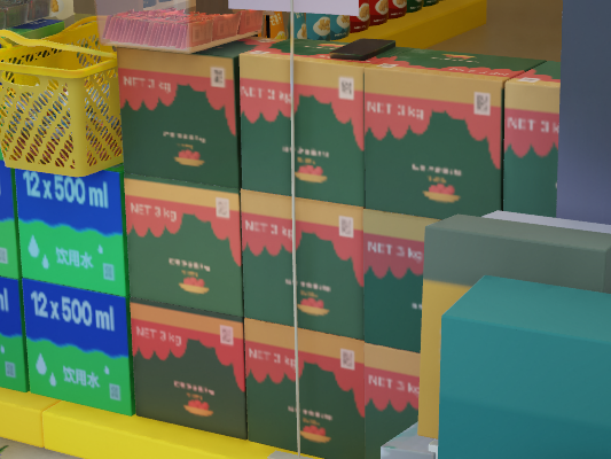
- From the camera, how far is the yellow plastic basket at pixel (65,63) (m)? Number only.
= 3.78
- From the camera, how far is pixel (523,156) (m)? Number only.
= 3.05
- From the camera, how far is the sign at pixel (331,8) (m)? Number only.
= 3.18
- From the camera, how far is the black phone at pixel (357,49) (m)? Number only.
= 3.29
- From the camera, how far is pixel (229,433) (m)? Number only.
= 3.59
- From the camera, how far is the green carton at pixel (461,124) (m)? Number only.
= 3.10
